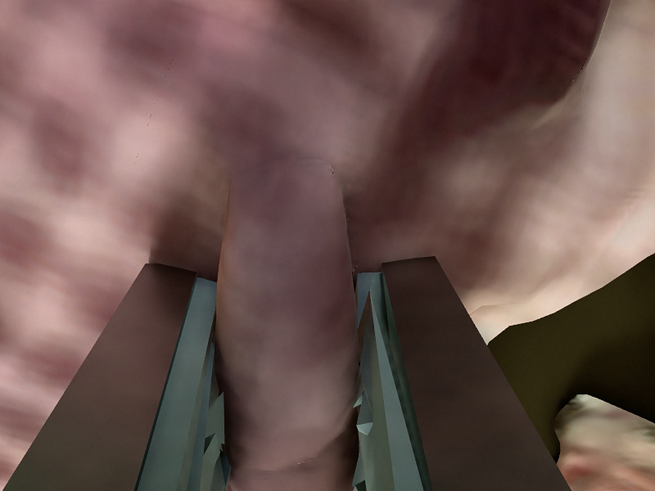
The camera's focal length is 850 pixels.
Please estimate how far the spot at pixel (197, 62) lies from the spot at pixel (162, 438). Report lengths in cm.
2.9 centimetres.
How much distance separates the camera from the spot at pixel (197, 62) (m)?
0.062 metres.
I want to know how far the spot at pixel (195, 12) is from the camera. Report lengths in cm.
6.4 centimetres.
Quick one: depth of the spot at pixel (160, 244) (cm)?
6.6 centimetres.
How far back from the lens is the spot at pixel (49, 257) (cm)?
7.2 centimetres.
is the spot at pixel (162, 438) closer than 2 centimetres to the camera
No.
